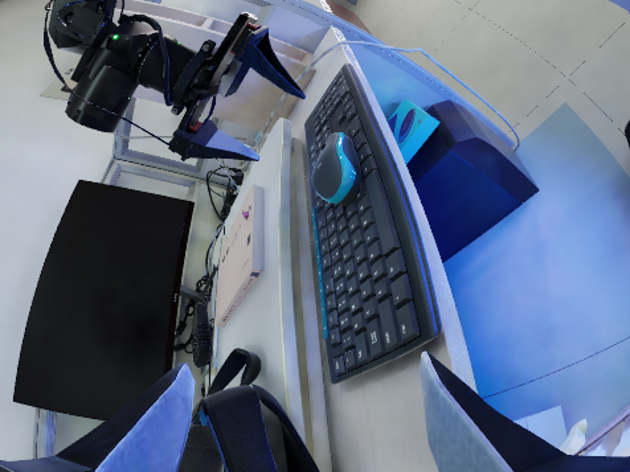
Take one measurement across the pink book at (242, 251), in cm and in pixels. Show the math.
Real size ≈ 19.2 cm
Edges: (237, 307), (249, 190)
Size in the image = sqrt((249 - 237)^2 + (307 - 190)^2) = 118 px
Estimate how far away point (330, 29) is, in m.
0.600
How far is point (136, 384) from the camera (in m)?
0.529
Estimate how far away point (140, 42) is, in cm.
21.3
